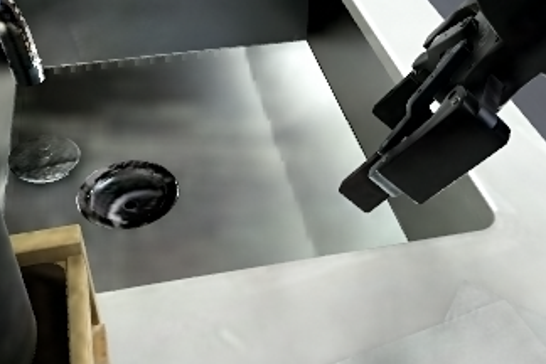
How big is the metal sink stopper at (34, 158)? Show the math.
Real size ≈ 8.0 cm
Endpoints: (8, 158), (78, 158)
Size in the image = 78 - 8 = 70 px
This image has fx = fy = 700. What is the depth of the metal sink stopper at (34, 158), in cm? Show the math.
Depth = focal length · real size / size in the image = 700 · 8.0 / 70 = 80.0 cm
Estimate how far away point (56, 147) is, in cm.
83.7
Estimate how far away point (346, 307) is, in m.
0.467
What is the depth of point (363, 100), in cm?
83.0
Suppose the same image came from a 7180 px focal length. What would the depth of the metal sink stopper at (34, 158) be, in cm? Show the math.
Depth = focal length · real size / size in the image = 7180 · 8.0 / 70 = 820.6 cm
